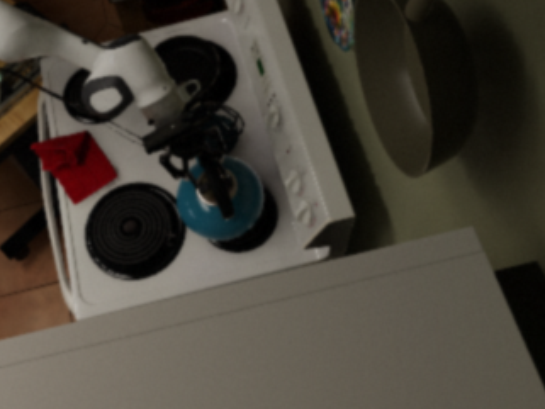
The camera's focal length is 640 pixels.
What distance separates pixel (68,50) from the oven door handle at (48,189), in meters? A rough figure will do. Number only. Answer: 0.5
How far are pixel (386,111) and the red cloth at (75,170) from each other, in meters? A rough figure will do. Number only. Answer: 1.0
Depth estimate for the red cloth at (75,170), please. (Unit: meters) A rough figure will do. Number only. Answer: 1.6
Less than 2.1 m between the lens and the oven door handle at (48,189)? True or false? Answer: true
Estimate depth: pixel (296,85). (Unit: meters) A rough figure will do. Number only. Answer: 1.4
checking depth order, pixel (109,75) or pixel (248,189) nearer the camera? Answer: pixel (109,75)
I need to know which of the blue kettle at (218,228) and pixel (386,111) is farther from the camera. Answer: blue kettle at (218,228)
